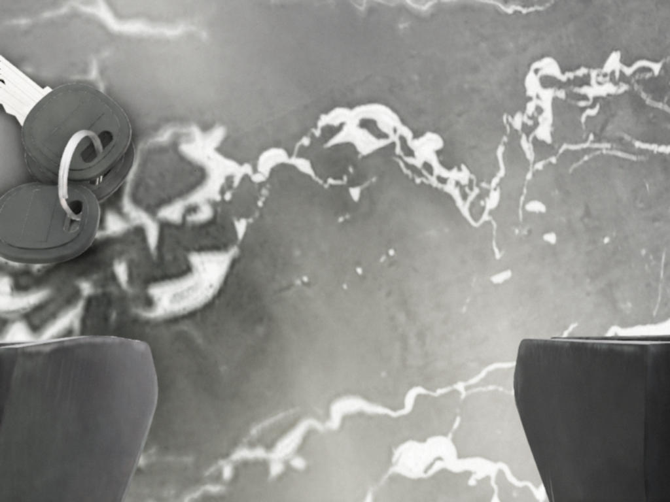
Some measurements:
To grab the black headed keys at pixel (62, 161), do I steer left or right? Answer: left
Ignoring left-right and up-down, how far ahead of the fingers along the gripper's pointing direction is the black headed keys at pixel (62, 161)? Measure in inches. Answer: 2.6 in
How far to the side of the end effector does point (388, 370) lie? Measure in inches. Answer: right: 0.6 in
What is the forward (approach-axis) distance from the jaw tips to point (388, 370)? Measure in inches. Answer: 2.4 in
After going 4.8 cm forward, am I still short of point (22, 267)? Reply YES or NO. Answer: YES
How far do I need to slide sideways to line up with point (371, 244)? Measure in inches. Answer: right: 0.4 in
